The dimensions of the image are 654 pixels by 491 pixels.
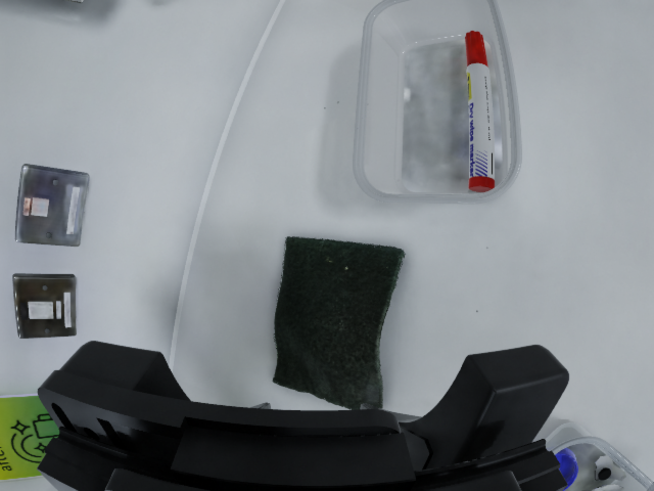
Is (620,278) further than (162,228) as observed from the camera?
No

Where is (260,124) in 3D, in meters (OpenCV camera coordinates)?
(-0.080, -0.145, 0.340)

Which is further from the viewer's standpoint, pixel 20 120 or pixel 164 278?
pixel 164 278

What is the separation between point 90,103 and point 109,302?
24.5 centimetres

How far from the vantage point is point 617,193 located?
13.5 cm

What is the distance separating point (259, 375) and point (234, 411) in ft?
1.002

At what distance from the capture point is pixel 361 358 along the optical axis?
215 millimetres

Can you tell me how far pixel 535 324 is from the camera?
0.543 feet

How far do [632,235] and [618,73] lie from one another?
0.125 metres

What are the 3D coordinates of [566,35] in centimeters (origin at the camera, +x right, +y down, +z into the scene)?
(19.3, -16.9, 14.9)

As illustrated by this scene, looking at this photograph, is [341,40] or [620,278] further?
[341,40]

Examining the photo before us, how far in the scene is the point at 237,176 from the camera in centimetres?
35.4

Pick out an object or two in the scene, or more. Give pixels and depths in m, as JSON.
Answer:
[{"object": "red capped whiteboard marker", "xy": [481, 126], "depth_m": 0.178}, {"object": "dark green cloth", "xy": [319, 330], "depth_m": 0.242}]

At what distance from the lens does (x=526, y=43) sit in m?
0.170

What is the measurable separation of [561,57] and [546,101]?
0.047m

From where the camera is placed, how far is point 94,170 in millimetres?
263

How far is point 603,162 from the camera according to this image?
141mm

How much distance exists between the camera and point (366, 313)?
21.7 centimetres
